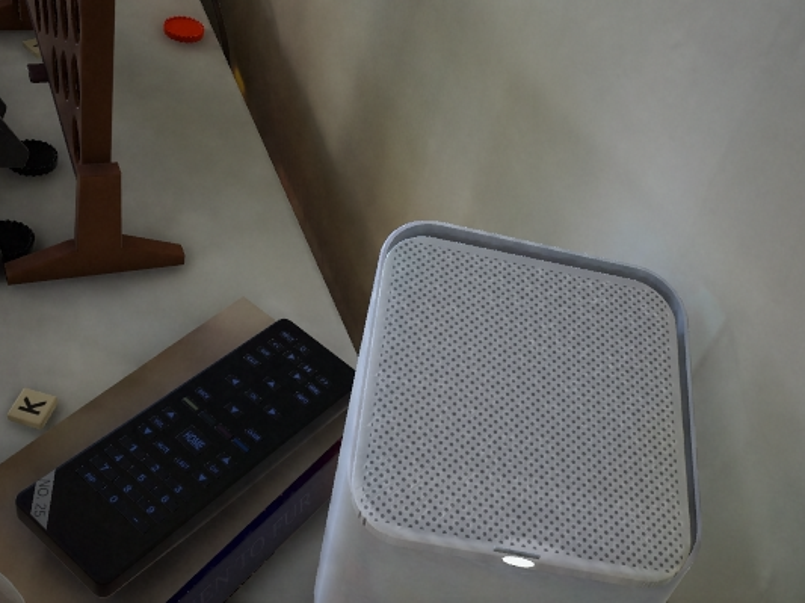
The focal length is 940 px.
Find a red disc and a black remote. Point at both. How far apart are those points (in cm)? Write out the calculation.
Red disc: pixel (175, 27), depth ≈ 73.8 cm
Black remote: pixel (153, 461), depth ≈ 40.2 cm
Gap in the image plane ≈ 29.3 cm
Depth gap = 73.8 − 40.2 = 33.6 cm
Distance = √(gap in the image plane² + depth gap²) = √(29.3² + 33.6²) = 44.6 cm
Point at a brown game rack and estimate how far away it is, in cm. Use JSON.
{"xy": [85, 27], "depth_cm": 44.3}
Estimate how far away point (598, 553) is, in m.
0.255
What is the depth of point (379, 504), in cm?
25.1
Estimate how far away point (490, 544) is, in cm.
25.1
